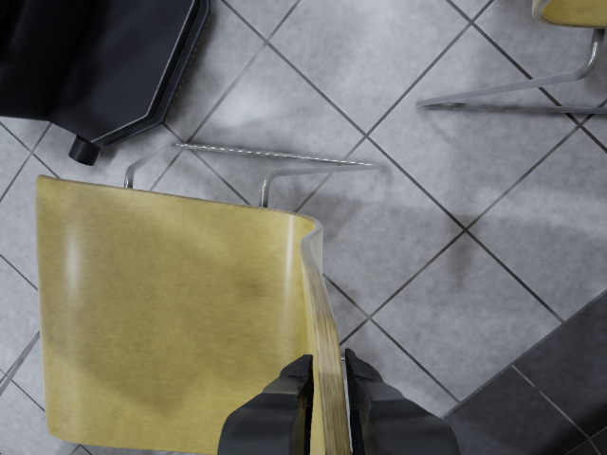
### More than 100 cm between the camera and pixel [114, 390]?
Nope.

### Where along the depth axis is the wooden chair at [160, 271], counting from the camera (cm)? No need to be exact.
56 cm.

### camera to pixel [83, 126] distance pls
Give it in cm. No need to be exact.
94 cm.

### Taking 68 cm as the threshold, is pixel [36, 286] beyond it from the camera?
Yep.

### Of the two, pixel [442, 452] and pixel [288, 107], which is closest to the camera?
Pixel [442, 452].

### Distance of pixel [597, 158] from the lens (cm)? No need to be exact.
84 cm.

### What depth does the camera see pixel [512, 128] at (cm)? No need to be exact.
86 cm.

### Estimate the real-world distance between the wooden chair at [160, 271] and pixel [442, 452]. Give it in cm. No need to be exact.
51 cm.

